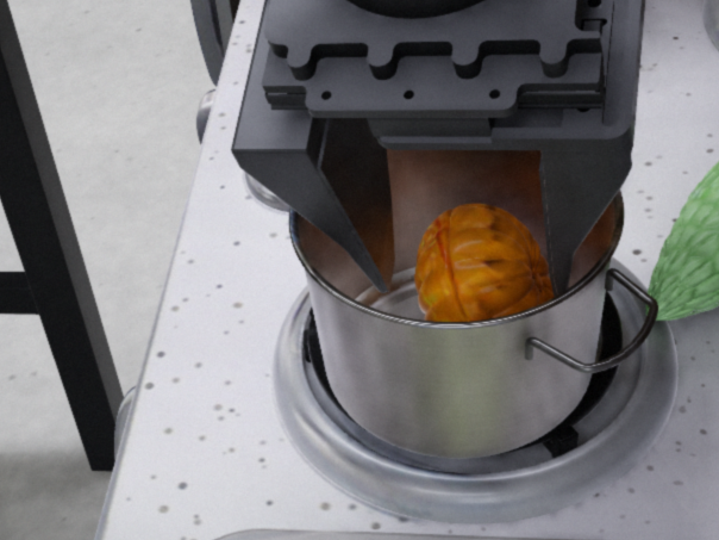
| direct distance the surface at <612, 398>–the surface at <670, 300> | 3.7 centimeters. |
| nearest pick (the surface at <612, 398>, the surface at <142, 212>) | The surface at <612, 398>. |
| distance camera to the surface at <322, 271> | 43.4 centimeters. |
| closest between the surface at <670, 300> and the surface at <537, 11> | The surface at <537, 11>. |
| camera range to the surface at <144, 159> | 153.6 centimeters. |
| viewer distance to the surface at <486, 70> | 32.8 centimeters. |
